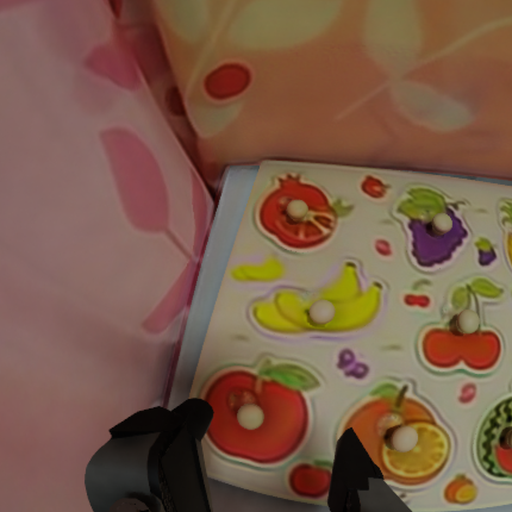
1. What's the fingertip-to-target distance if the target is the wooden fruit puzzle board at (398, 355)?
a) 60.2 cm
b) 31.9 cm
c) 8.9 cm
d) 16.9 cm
c) 8.9 cm
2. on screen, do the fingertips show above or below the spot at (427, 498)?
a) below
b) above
b) above
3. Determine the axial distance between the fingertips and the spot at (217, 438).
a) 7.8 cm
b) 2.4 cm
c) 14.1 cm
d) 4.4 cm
d) 4.4 cm
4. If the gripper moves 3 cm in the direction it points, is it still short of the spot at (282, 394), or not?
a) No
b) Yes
b) Yes
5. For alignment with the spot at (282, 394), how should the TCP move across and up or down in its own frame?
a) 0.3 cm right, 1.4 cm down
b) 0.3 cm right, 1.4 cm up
a) 0.3 cm right, 1.4 cm down
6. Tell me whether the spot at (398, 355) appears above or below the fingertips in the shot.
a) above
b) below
a) above
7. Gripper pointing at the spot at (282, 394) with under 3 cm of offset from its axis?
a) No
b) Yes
b) Yes
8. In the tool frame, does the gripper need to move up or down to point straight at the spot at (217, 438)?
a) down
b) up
a) down
